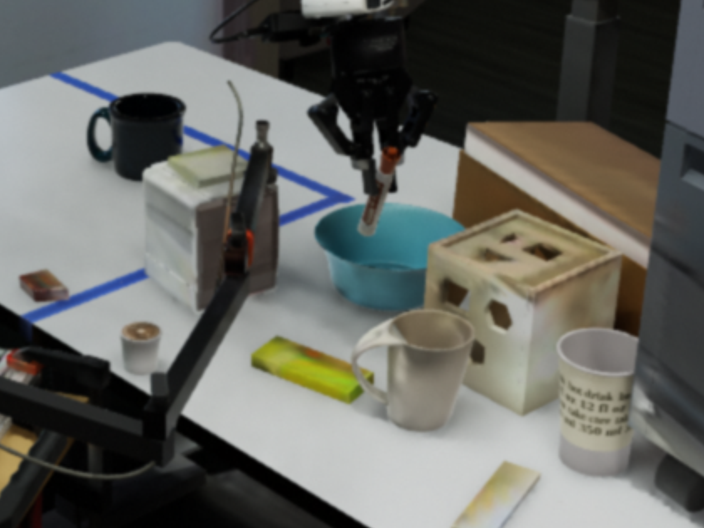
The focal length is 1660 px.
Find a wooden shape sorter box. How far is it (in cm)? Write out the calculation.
Location: (498, 307)
Endpoints: (477, 392), (548, 223)
Apparent size = √((548 − 477)² + (392 − 223)²) = 183 px
Actual size ≈ 20.0 cm
Distance from the camera = focal length × actual size ÷ apparent size = 1660 × 20.0 ÷ 183 = 181.4 cm
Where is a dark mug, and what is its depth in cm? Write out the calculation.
Location: (153, 131)
Endpoints: (87, 132), (182, 140)
Apparent size = √((182 − 87)² + (140 − 132)²) = 95 px
Actual size ≈ 13.3 cm
Distance from the camera = focal length × actual size ÷ apparent size = 1660 × 13.3 ÷ 95 = 232.4 cm
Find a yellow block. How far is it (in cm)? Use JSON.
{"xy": [279, 364], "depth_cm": 176.6}
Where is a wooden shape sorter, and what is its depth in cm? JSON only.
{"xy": [525, 238], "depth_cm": 176.6}
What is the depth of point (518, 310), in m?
1.67
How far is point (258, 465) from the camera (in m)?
1.62
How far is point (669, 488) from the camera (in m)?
1.55
